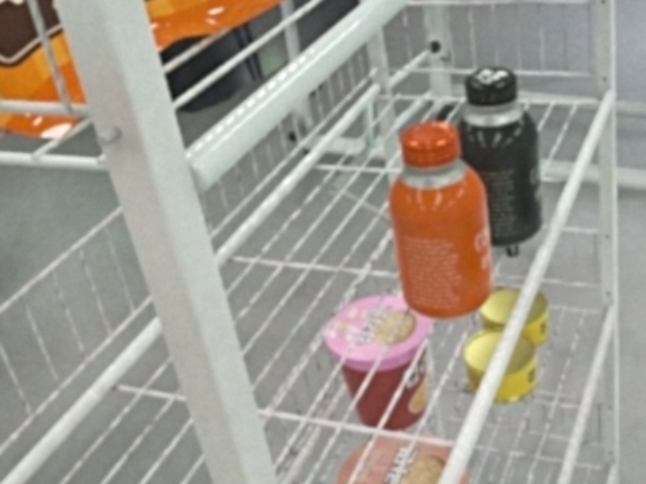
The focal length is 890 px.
- Euclidean the orange capped bottle at pixel (421, 219)–the white wire rack at pixel (110, 67): 0.4 m
- the orange capped bottle at pixel (421, 219) range from camera: 0.6 m
- the white wire rack at pixel (110, 67) distance to camera: 0.2 m
- viewer distance to point (330, 312): 1.7 m
- measured distance point (286, 284) to point (446, 323): 0.4 m
